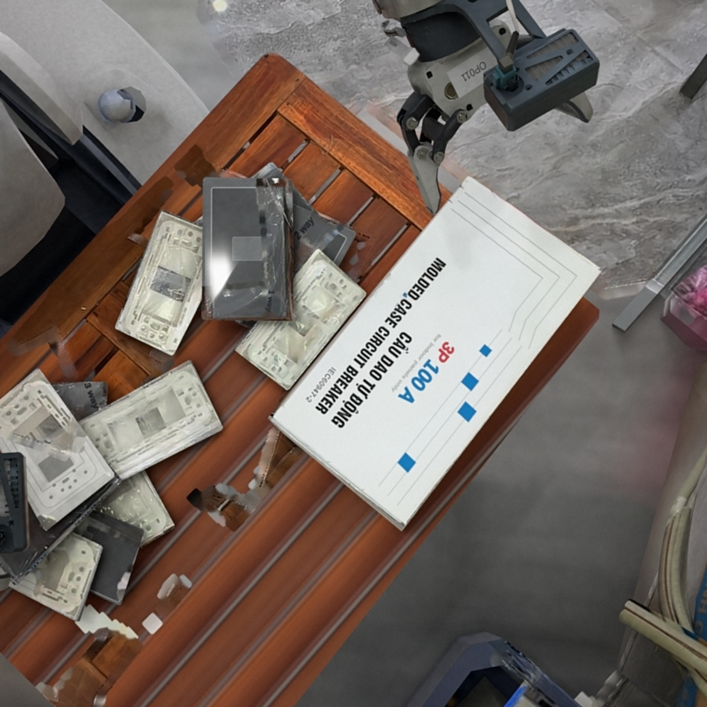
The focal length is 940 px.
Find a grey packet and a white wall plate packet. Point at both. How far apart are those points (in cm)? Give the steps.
Grey packet: pixel (260, 260), depth ≈ 90.8 cm
White wall plate packet: pixel (177, 246), depth ≈ 93.1 cm
Difference in the image plane ≈ 8.6 cm
Depth difference = 93.1 - 90.8 = 2.3 cm
Distance = sqrt(difference in the image plane^2 + depth difference^2) = sqrt(8.6^2 + 2.3^2) = 8.9 cm
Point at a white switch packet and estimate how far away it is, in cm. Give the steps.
Location: (285, 340)
Edges: (261, 369), (342, 271)
Size in the image = sqrt((342 - 261)^2 + (369 - 271)^2) = 127 px
Real size ≈ 12.6 cm
Distance from the camera = focal length * real size / size in the image = 940 * 12.6 / 127 = 93.3 cm
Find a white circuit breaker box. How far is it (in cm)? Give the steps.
Location: (464, 272)
Edges: (334, 475), (531, 219)
Size in the image = sqrt((531 - 334)^2 + (475 - 219)^2) = 323 px
Real size ≈ 29.9 cm
Distance from the camera = focal length * real size / size in the image = 940 * 29.9 / 323 = 87.0 cm
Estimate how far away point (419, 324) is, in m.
0.857
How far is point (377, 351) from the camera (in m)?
0.854
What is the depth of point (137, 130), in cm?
119.2
